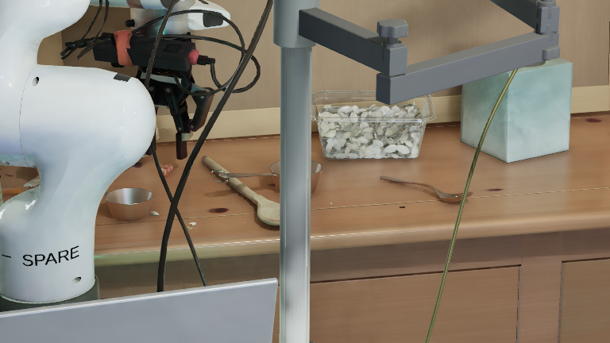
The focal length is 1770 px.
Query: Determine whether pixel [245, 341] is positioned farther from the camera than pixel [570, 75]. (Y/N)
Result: N.
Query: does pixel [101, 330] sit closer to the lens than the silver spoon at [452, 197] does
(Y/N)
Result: Y.
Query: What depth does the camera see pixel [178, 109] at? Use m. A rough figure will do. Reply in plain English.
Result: 2.4 m.
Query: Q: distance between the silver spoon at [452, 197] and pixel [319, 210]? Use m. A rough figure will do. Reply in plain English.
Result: Looks like 0.2 m.
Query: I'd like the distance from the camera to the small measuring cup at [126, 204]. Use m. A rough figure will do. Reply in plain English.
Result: I'd say 2.3 m.
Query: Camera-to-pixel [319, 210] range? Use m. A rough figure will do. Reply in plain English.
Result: Close to 2.3 m.
